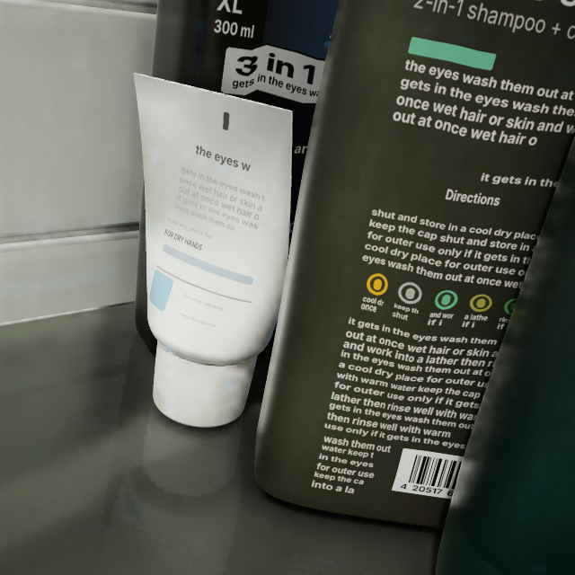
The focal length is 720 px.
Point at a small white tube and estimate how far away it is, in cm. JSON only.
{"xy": [230, 271], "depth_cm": 18.8}
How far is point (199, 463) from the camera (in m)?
0.195
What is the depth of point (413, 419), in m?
0.168
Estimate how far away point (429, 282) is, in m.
0.154
